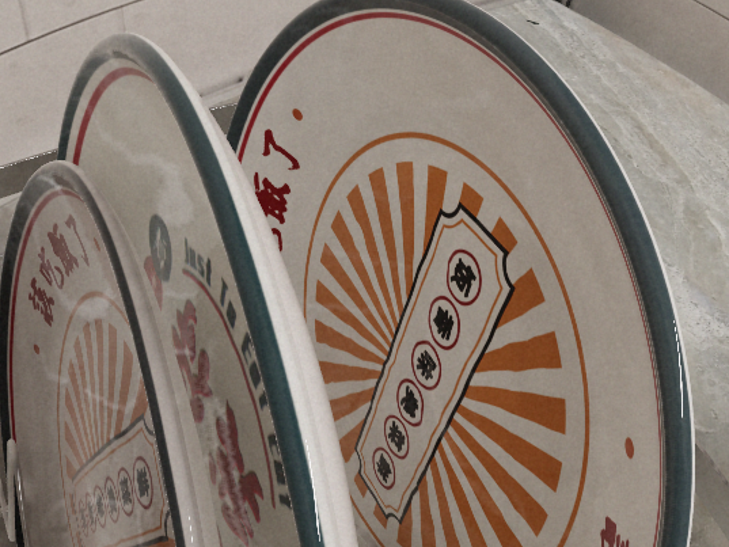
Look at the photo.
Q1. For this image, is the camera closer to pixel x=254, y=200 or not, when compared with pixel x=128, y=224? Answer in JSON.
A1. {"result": true}

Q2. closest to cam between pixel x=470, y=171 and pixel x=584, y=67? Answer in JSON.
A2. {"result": "pixel x=470, y=171"}

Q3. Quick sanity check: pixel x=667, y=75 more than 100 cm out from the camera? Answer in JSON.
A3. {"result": false}

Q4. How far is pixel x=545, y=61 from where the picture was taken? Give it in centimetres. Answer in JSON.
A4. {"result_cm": 11.2}

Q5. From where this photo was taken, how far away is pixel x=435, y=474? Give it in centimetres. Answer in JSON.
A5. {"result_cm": 18.2}

